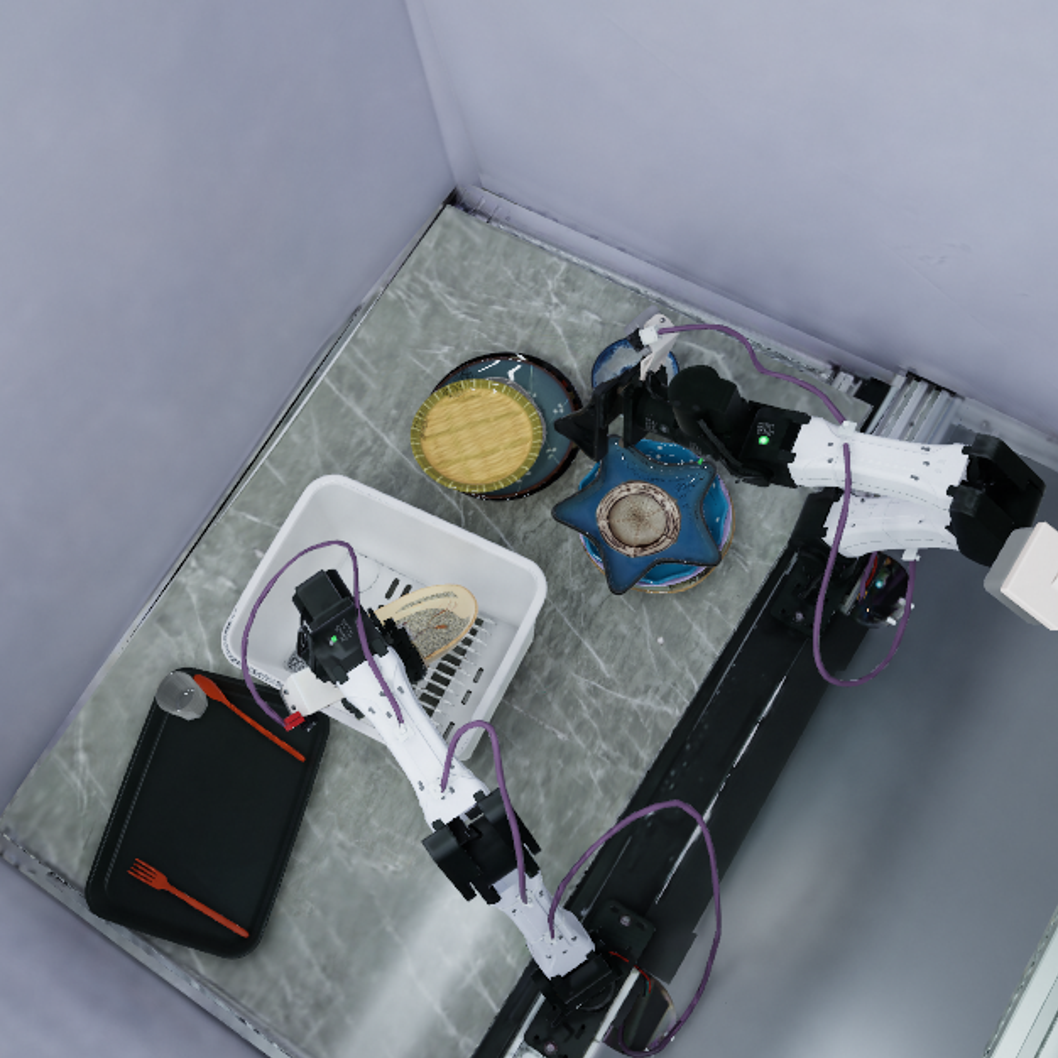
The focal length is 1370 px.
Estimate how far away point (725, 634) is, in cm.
177.7
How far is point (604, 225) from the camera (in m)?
2.040
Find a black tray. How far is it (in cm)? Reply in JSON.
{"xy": [196, 788], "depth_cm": 182.6}
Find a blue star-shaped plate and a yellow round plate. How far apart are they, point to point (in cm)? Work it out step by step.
Blue star-shaped plate: pixel (629, 497), depth ~ 181.6 cm
Yellow round plate: pixel (489, 450), depth ~ 186.4 cm
Offset in the image plane ~ 19.6 cm
Depth offset = 186.4 - 181.6 = 4.8 cm
Straight-line distance = sqrt(offset in the image plane**2 + depth offset**2) = sqrt(19.6**2 + 4.8**2) = 20.2 cm
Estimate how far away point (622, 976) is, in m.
1.638
